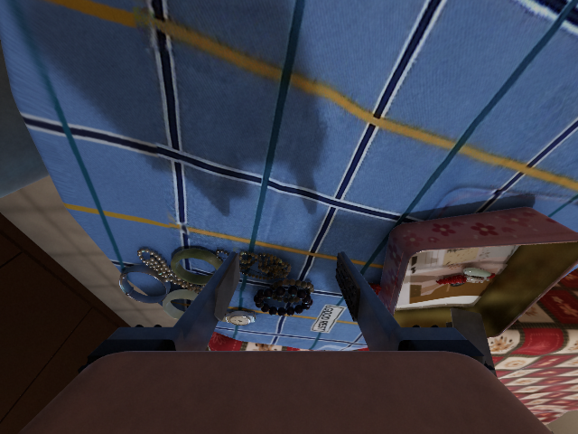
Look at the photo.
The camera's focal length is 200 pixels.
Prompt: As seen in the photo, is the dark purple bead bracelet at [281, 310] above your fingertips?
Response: No.

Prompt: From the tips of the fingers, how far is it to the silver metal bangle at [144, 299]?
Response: 0.268 meters.

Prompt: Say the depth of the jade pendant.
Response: 0.266 meters.

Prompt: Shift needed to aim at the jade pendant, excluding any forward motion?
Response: Right by 0.231 meters, then down by 0.067 meters.

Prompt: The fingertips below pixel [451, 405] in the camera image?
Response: No.

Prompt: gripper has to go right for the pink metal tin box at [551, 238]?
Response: Yes.

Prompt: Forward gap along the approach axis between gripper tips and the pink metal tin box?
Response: 0.013 meters.

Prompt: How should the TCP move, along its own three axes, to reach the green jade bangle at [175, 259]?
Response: Left by 0.136 meters, then down by 0.028 meters, then forward by 0.063 meters.

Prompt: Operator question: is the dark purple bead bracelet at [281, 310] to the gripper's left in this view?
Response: Yes.

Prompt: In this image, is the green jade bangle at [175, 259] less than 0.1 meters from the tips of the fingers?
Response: No.

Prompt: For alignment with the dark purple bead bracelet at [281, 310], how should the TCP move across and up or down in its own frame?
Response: Left by 0.012 meters, then down by 0.146 meters.

